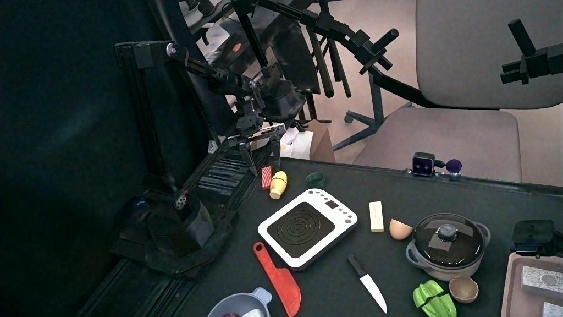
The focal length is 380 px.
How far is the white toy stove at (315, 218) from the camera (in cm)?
84.9
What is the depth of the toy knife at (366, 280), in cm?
70.8
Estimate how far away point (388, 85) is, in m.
1.74
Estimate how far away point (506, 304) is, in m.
0.61
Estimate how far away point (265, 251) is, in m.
0.82
